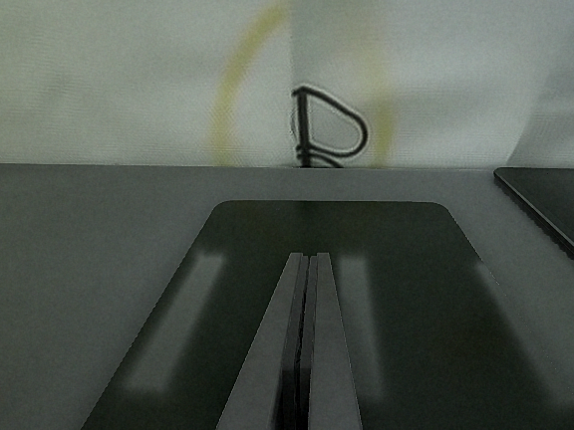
Q1. what is the distance from camera to the point at column 123, row 241 minus the distance to the point at column 486, row 402
[a] 8.7 cm
[b] 6.0 cm
A1. a

Q2. what is the distance from camera to the point at column 148, row 269 minus the distance to the point at column 483, row 420
[a] 14.2 cm
[b] 7.1 cm
A2. b

Q3. what is the distance from camera to the point at column 383, row 229 minus the distance to the point at column 473, row 371
[a] 4.2 cm
[b] 6.3 cm
A3. b

